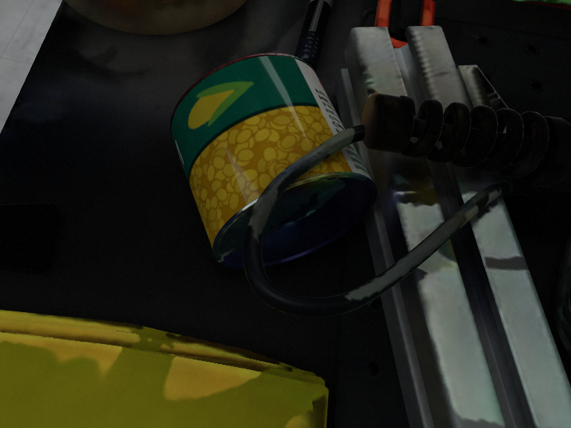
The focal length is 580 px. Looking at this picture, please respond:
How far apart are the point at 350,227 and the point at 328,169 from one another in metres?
0.050

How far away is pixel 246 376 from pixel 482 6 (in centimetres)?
25.2

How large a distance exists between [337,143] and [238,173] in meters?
0.034

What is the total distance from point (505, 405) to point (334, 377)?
0.060 metres

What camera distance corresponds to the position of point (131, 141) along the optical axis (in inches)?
10.35

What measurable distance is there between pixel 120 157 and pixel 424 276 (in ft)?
0.476

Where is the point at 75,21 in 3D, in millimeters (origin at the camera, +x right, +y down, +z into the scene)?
(-107, -98, 294)

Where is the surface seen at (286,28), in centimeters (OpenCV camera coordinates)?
(0.1, -9.8, 30.8)

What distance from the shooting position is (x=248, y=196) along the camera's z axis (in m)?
0.188

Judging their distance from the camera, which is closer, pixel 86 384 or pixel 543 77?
pixel 86 384

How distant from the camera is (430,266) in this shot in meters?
0.189

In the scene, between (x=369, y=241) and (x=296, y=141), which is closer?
(x=296, y=141)

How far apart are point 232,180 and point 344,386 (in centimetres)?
8.3

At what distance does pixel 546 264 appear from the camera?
0.241 meters

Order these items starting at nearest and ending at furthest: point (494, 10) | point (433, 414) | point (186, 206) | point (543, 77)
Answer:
1. point (433, 414)
2. point (186, 206)
3. point (543, 77)
4. point (494, 10)

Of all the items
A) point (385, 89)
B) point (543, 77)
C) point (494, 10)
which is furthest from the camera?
point (494, 10)

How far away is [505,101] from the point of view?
11.13 inches

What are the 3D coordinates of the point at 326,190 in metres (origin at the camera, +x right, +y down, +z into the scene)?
(0.014, -0.008, 0.201)

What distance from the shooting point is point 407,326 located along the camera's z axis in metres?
0.204

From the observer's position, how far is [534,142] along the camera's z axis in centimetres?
19.4

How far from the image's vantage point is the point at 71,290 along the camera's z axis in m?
0.226

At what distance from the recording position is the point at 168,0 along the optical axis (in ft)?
0.910

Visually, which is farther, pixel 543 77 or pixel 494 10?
pixel 494 10
